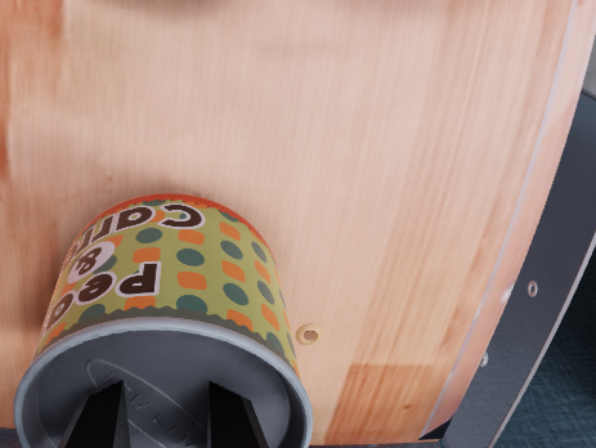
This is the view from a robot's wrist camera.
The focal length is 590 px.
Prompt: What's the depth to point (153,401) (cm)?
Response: Point (153,401) sits about 12.5 centimetres away.

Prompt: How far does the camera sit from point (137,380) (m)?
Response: The camera is 0.122 metres from point (137,380).

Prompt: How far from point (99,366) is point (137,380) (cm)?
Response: It's about 0.9 centimetres.

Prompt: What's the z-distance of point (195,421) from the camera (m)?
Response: Somewhere near 0.130 metres.

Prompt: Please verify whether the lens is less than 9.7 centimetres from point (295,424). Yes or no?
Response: No

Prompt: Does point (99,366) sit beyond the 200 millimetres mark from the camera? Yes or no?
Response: No

